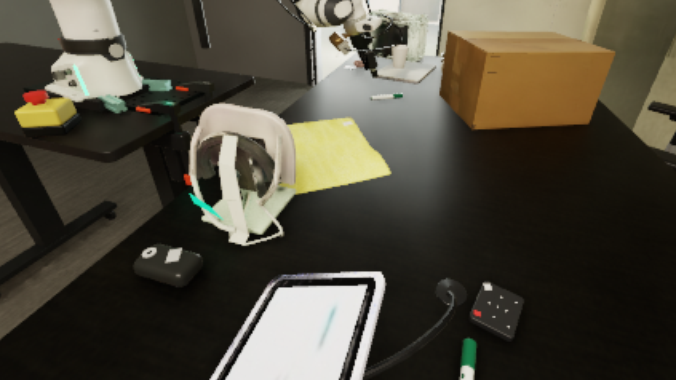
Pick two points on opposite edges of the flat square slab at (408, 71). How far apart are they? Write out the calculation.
Real span ≈ 22.1 cm
Opposite edges: (383, 68), (428, 74)
Span in the image = √((428 - 383)² + (74 - 68)²) = 45 px
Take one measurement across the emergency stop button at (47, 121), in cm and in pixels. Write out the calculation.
Real span ≈ 7.9 cm
Opposite edges: (47, 99), (47, 135)
Span in the image = 135 - 99 = 36 px
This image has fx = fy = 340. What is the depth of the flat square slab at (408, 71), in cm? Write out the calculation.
Distance = focal length · real span / span in the image = 340 · 22.1 / 45 = 167.0 cm
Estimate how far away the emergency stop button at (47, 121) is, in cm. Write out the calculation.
Distance = focal length · real span / span in the image = 340 · 7.9 / 36 = 74.6 cm
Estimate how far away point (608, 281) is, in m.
0.607
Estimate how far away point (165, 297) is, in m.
0.541
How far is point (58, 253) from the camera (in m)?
1.522
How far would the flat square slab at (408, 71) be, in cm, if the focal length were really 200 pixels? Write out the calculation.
Distance = focal length · real span / span in the image = 200 · 22.1 / 45 = 98.2 cm
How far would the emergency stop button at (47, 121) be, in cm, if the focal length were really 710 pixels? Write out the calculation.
Distance = focal length · real span / span in the image = 710 · 7.9 / 36 = 155.8 cm
